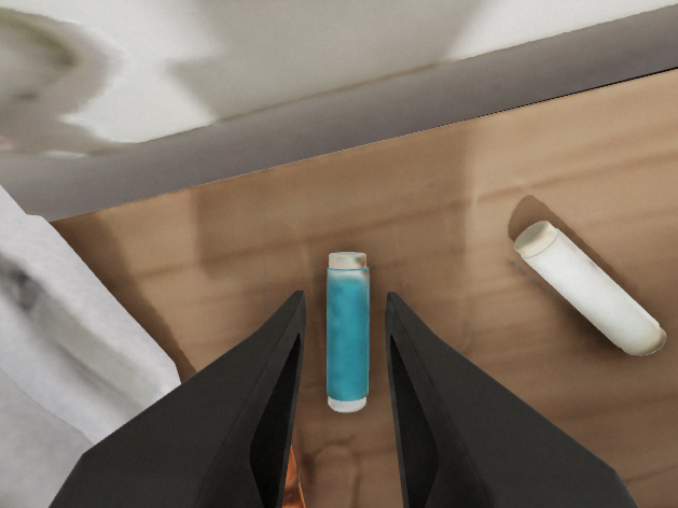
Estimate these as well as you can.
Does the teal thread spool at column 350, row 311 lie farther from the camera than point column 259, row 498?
Yes.
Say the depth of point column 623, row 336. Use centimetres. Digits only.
11.9
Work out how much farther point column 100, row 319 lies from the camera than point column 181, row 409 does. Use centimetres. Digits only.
6.9
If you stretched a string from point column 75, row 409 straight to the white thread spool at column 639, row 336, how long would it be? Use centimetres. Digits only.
20.1
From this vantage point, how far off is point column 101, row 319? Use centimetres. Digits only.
12.3
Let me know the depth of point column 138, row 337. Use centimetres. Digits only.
13.1
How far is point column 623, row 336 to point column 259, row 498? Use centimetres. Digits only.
13.1
